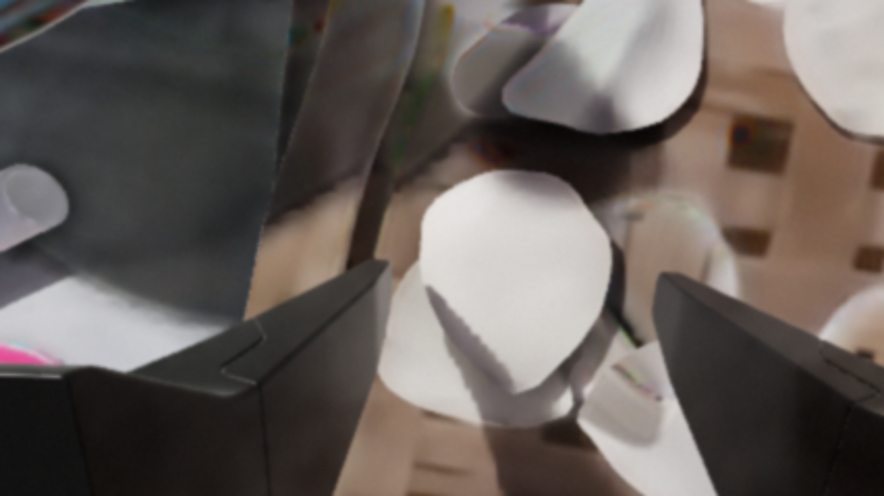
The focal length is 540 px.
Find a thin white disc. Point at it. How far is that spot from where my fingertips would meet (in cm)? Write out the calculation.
Where the fingertips would meet: pixel (524, 292), depth ~ 11.0 cm
Thin white disc: pixel (542, 297), depth ~ 11.8 cm
Forward = object depth - fingertip depth = 11.8 - 11.0 = 0.8 cm
Right of the fingertips ~ 0.4 cm
Down from the fingertips ~ 0.3 cm
Total distance = sqrt(forward**2 + right**2 + down**2) = sqrt(0.8**2 + 0.4**2 + 0.3**2) = 0.9 cm
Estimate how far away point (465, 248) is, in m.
0.117
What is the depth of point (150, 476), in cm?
4.1
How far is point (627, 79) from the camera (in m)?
0.121
